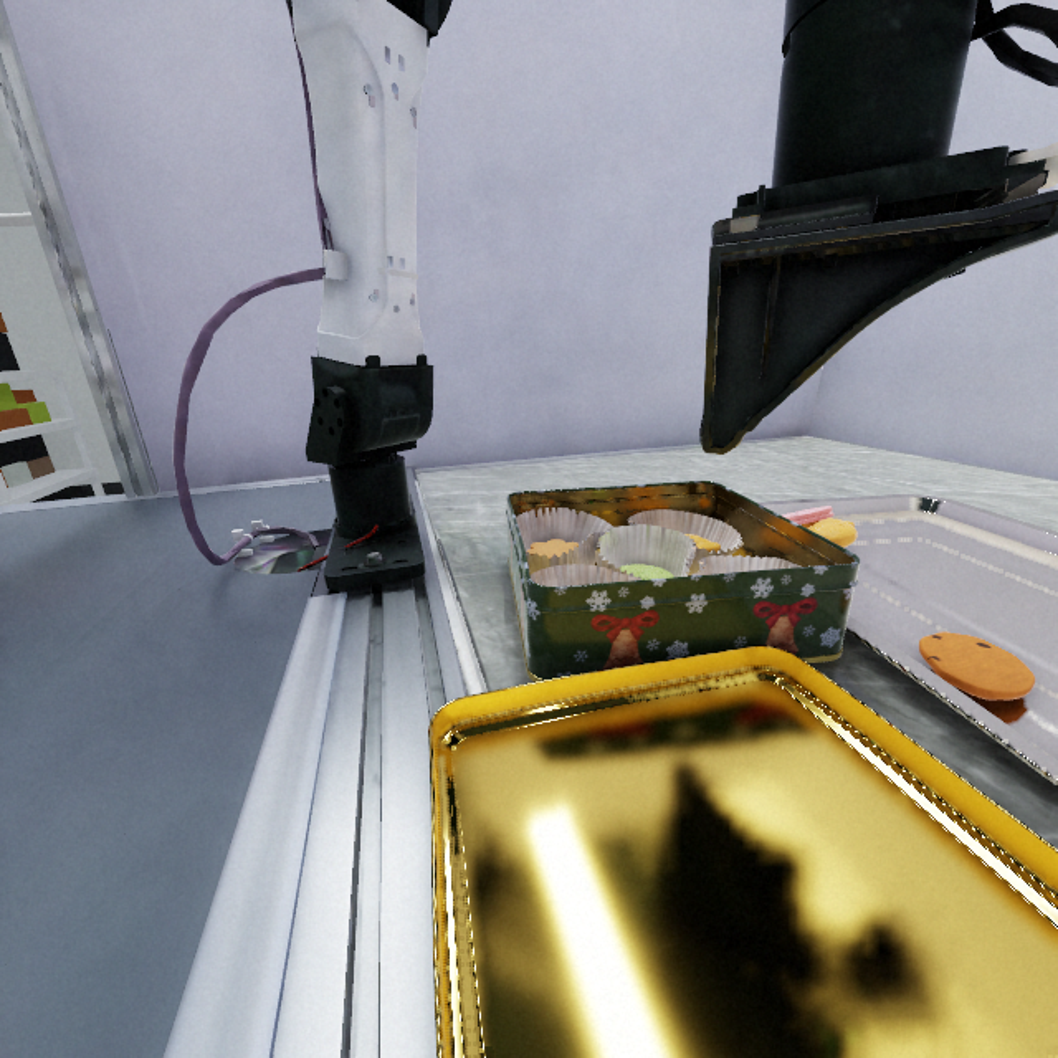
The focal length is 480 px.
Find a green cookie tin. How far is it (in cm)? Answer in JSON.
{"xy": [653, 605], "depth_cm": 22.8}
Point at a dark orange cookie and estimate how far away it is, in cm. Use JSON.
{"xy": [1002, 670], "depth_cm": 22.2}
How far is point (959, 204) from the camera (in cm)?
16.5
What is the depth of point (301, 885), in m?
0.152
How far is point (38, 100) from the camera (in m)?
0.481
